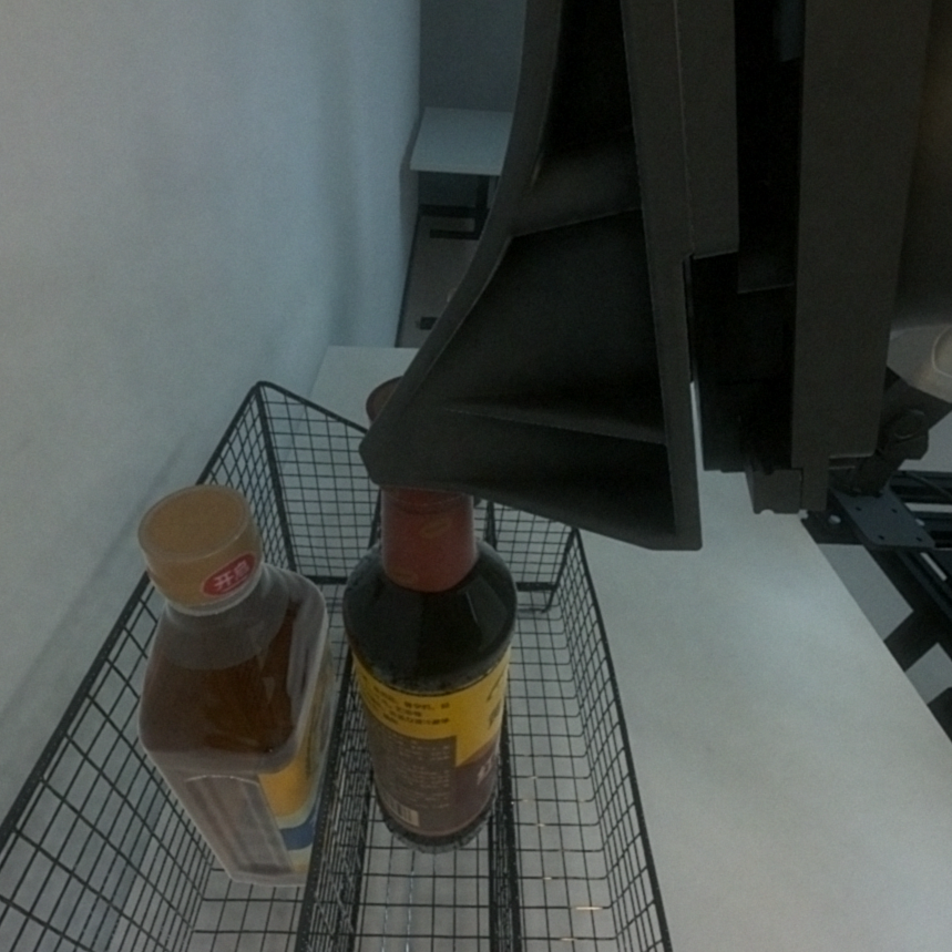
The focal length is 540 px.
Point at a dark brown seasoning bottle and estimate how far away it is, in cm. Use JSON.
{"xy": [429, 687], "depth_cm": 16.9}
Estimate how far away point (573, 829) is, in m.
0.363
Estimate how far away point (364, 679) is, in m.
0.189
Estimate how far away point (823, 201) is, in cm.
6.2
